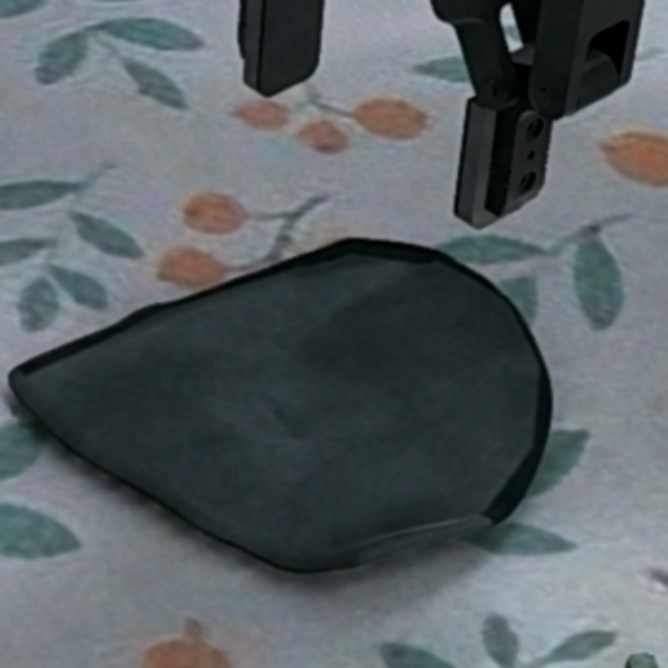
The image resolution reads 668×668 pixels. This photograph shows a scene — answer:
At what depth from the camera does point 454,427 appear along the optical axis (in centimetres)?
102.6

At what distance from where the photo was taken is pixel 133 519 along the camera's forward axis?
1000 millimetres

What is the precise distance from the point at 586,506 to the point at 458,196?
100 millimetres

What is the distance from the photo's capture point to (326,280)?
3.574 feet

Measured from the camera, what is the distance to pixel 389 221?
112.3cm

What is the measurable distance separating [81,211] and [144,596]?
0.17 m

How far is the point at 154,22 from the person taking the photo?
1.20m

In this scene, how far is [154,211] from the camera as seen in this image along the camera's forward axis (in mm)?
1116

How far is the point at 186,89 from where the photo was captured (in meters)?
1.17

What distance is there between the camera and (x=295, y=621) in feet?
3.19

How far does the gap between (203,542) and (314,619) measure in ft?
0.13

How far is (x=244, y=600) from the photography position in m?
0.98

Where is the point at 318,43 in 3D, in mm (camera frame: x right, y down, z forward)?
(-4, -76, 1023)

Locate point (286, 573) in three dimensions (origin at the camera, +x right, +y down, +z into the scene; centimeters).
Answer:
(-1.2, 6.1, 98.8)

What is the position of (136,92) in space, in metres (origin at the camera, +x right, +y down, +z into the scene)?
(-0.059, -0.072, 1.167)
